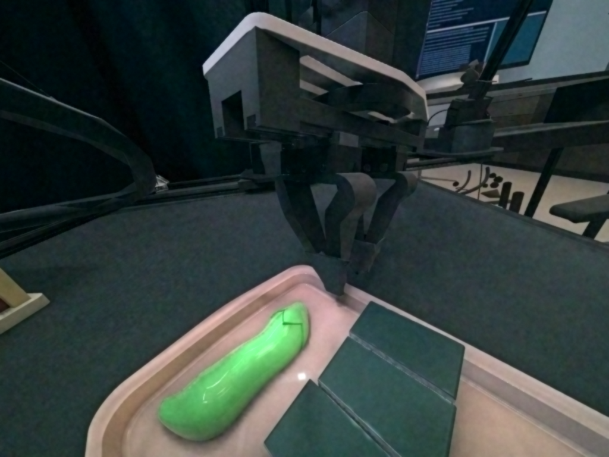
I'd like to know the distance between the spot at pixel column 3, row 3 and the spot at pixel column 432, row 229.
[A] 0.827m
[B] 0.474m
[A]

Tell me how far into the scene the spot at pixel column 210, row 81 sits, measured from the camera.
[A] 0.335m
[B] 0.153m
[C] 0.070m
[C]

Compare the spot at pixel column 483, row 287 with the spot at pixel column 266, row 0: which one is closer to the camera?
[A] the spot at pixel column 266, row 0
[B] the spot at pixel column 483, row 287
[B]

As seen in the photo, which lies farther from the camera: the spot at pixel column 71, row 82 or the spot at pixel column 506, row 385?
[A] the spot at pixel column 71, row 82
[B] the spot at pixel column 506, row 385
[A]

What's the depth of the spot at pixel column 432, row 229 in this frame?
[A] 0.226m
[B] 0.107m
[A]

